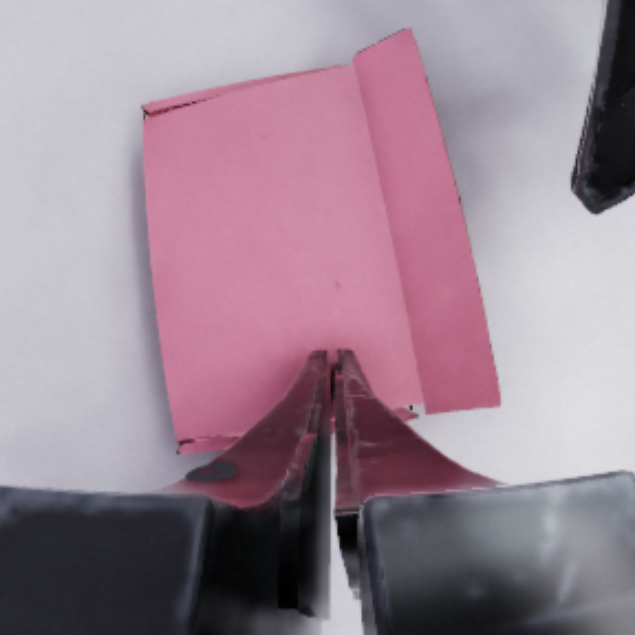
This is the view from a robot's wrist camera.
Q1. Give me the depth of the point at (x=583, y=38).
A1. about 0.191 metres

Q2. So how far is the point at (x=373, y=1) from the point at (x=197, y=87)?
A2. about 0.090 metres

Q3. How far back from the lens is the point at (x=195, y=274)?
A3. about 0.158 metres

